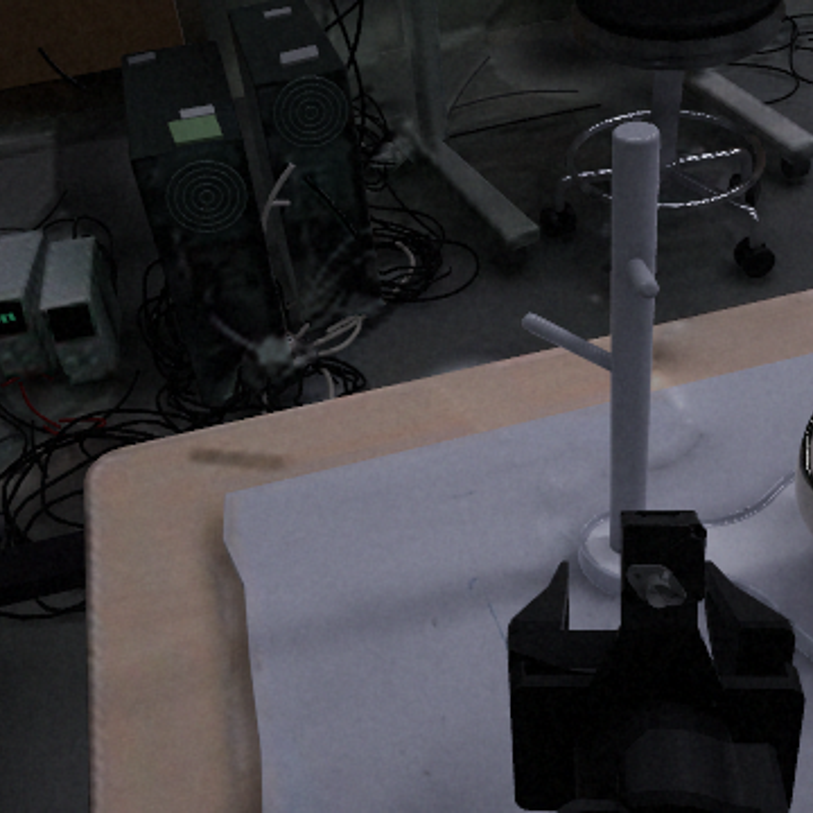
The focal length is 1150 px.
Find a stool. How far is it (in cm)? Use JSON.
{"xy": [644, 25], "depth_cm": 168.9}
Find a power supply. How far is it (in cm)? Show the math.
Location: (80, 276)
Opposite edges: (56, 241), (103, 381)
Size in pixels = sqrt((103 - 56)^2 + (381 - 241)^2) = 148 px
Real size: about 26.8 cm
Depth = focal length * real size / size in pixels = 1150 * 26.8 / 148 = 208.2 cm
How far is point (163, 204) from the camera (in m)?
1.69
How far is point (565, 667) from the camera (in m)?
0.41
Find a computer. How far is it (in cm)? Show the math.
Location: (208, 296)
Opposite edges: (162, 47), (237, 368)
Size in pixels = sqrt((237 - 162)^2 + (368 - 47)^2) = 330 px
Real size: about 54.7 cm
Depth = focal length * real size / size in pixels = 1150 * 54.7 / 330 = 190.6 cm
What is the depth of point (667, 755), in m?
0.37
